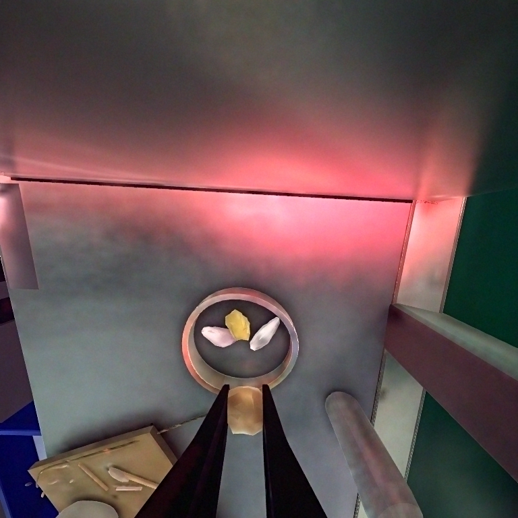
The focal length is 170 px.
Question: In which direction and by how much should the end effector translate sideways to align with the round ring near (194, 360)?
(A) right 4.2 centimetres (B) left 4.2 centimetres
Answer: (B)

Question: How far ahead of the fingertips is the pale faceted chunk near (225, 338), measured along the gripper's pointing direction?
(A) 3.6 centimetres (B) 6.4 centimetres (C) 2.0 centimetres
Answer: (A)

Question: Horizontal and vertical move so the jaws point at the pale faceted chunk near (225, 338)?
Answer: left 1.8 centimetres, up 0.6 centimetres

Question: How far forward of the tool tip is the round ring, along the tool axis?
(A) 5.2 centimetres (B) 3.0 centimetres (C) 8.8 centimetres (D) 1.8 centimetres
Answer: (B)

